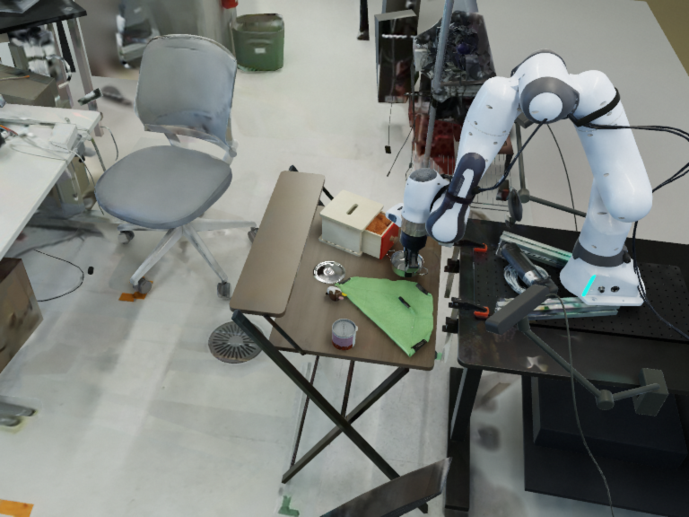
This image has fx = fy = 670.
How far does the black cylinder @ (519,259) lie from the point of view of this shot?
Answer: 1.9 metres
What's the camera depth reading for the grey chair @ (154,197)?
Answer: 2.6 metres
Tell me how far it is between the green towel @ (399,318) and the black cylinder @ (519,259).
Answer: 0.4 metres
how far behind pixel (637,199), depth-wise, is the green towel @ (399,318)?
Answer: 0.4 metres
